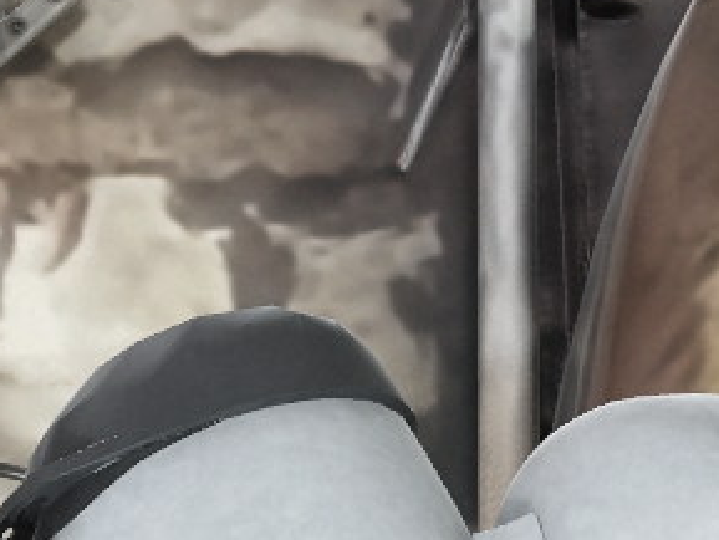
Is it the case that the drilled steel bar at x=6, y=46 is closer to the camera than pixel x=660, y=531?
no
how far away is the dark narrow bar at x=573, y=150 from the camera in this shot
7.2 feet
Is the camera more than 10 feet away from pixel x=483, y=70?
no
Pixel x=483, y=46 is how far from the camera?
7.2 feet
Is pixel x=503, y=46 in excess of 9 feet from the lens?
no
